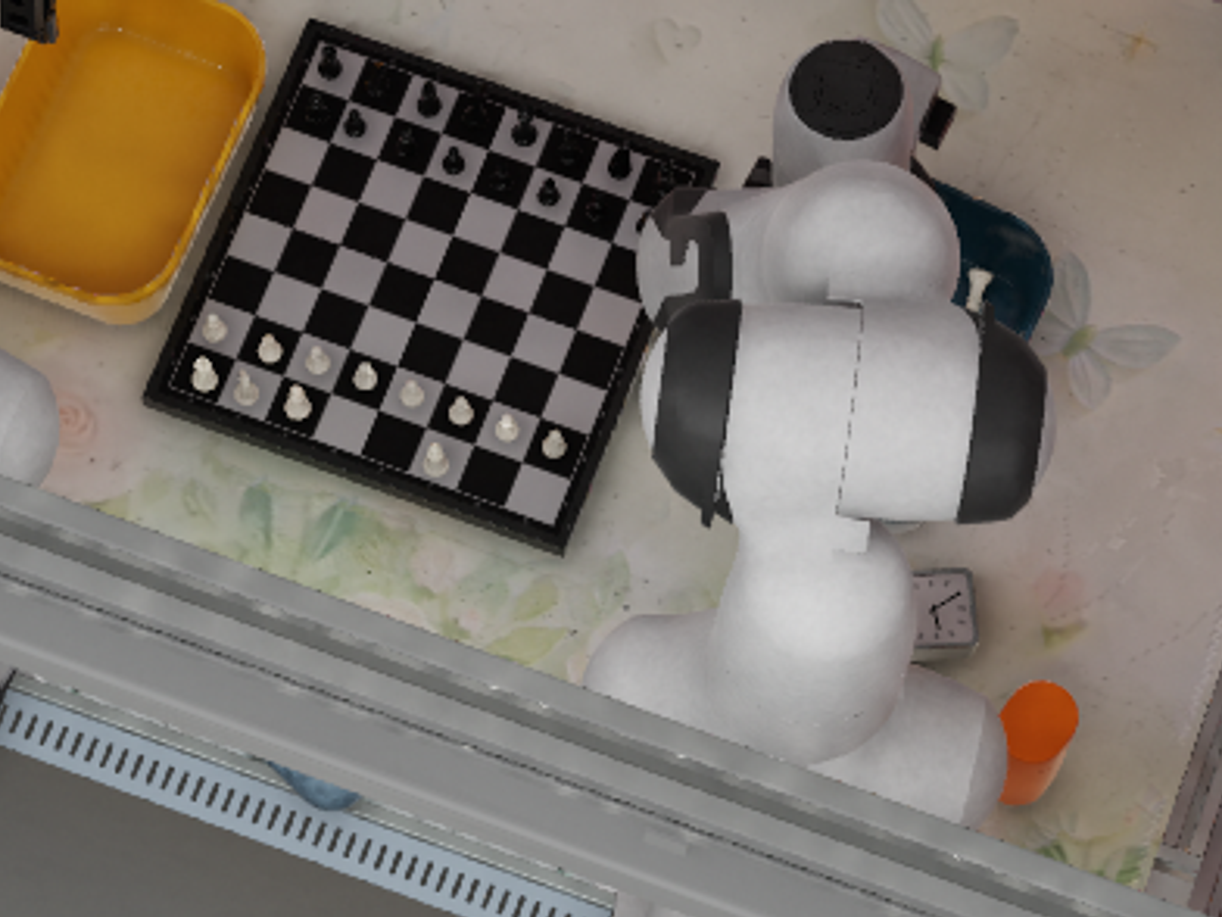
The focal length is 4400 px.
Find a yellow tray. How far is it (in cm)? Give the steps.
Position in the image: (73, 126)
Endpoints: (3, 90), (218, 192)
Size in pixels = √((218 - 3)² + (192 - 90)²) = 238 px
Real size ≈ 16.9 cm
Depth = focal length · real size / size in pixels = 4400 · 16.9 / 238 = 312.4 cm
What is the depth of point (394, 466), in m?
3.026
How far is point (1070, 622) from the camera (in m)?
3.024
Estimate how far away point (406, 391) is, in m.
3.025
